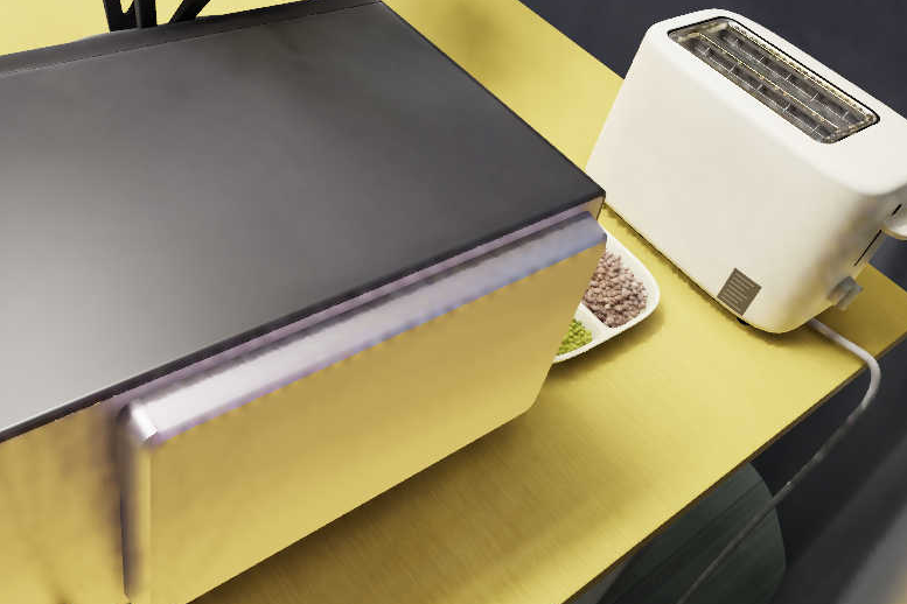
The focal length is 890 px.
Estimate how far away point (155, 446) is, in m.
0.335
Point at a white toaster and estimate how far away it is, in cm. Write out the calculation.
Pixel: (711, 148)
Opposite edges: (621, 86), (873, 254)
Size in the image = √((873 − 621)² + (254 − 86)²) = 303 px
Actual size ≈ 22.7 cm
Distance = focal length × actual size ÷ size in the image = 890 × 22.7 ÷ 303 = 66.7 cm
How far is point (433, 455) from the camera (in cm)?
51.7
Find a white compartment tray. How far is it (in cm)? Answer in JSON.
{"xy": [640, 271], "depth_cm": 71.3}
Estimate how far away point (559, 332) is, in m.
0.515
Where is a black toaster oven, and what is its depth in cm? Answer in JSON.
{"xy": [235, 213], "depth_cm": 41.0}
